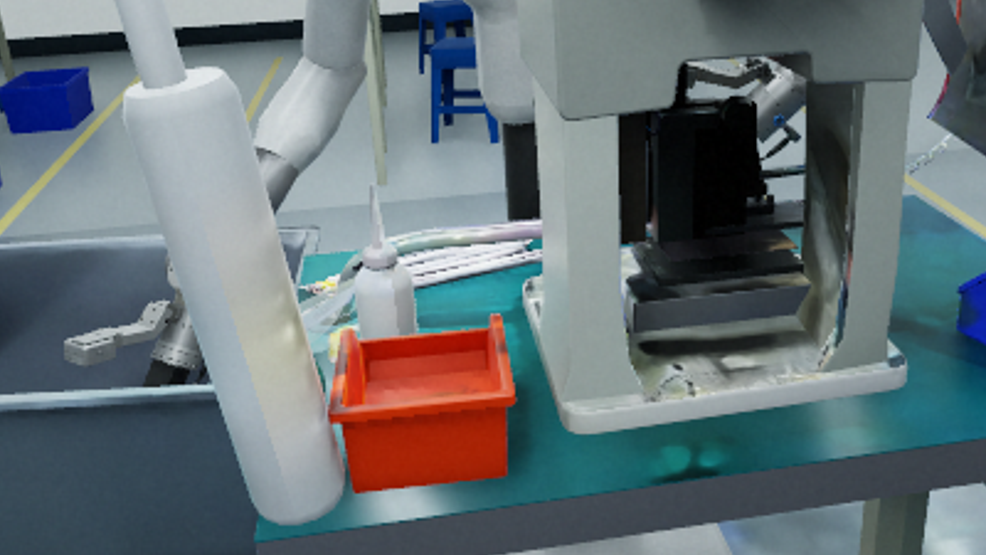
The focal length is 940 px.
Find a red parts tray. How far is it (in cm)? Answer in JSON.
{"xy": [393, 415], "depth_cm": 69.0}
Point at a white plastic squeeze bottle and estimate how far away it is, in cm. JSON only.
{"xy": [388, 277], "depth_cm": 89.1}
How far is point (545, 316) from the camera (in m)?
0.878
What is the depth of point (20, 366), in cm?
131.1
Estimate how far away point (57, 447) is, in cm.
95.7
